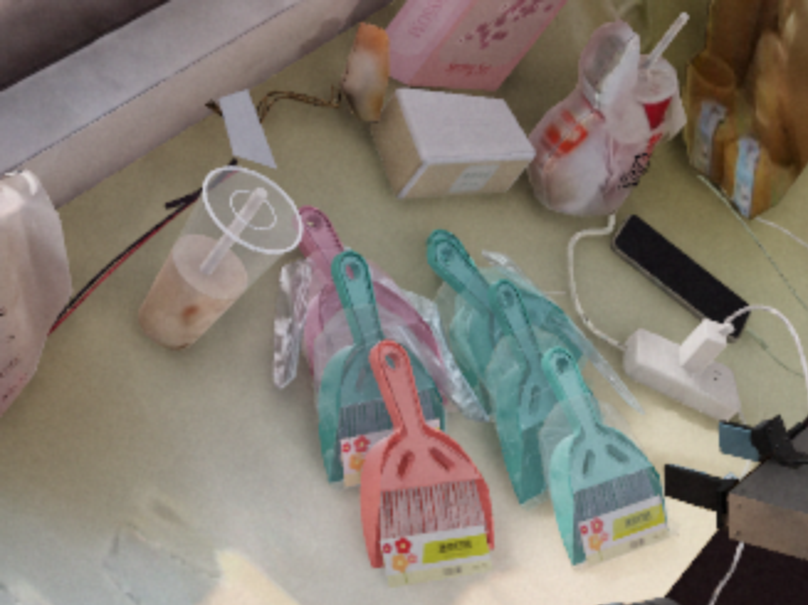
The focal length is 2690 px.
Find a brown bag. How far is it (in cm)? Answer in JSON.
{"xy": [742, 65], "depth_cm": 303.3}
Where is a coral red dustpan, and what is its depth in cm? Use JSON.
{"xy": [366, 482], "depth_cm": 223.3}
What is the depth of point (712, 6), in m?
3.04
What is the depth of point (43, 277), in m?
2.08
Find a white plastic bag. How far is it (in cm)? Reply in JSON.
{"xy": [611, 149], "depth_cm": 268.6}
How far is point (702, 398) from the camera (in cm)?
260.4
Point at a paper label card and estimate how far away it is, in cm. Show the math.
Pixel: (448, 554)
Edge pixels: (432, 533), (440, 580)
Size in the image = √((440 − 432)² + (580 − 533)²) = 48 px
Real size ≈ 3.9 cm
Depth = focal length × real size ÷ size in the image = 2690 × 3.9 ÷ 48 = 218.6 cm
